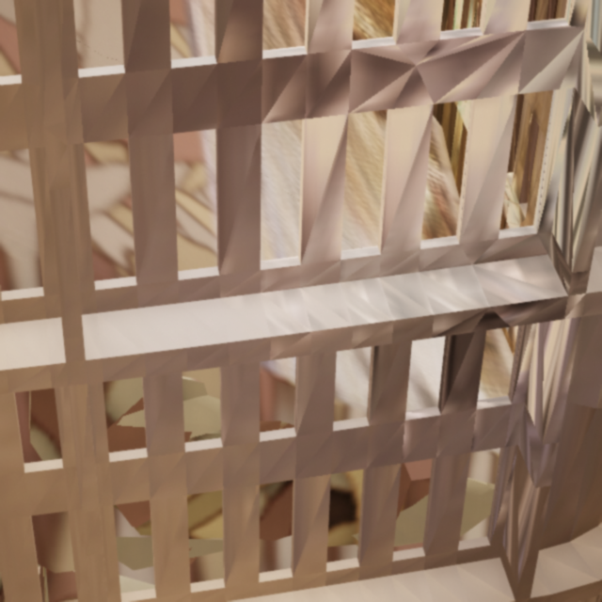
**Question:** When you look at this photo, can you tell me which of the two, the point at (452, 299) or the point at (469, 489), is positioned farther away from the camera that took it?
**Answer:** point at (469, 489)

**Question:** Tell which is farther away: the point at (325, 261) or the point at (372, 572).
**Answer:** point at (372, 572)

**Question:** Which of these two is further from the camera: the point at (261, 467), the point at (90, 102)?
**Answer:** point at (261, 467)

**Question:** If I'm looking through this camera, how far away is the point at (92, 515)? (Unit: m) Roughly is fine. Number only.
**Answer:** 0.28

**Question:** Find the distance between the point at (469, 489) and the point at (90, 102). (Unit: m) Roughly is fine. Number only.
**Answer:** 0.13

